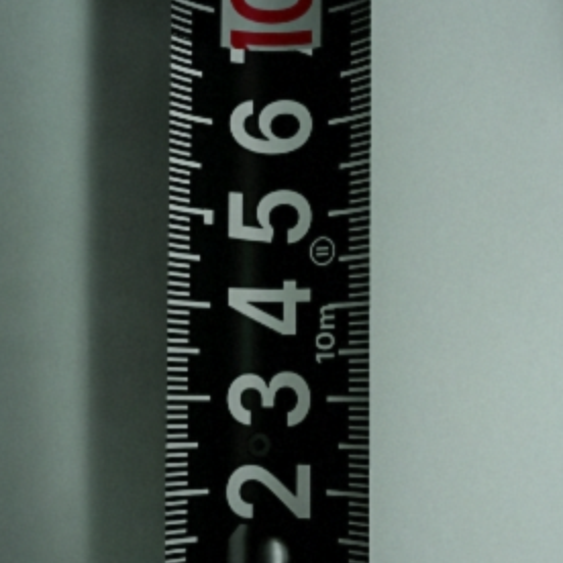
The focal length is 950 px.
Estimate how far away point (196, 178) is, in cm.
10.3
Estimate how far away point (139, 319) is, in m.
0.153
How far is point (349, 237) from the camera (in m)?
0.102
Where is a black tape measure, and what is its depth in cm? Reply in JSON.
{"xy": [292, 317], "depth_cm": 10.4}
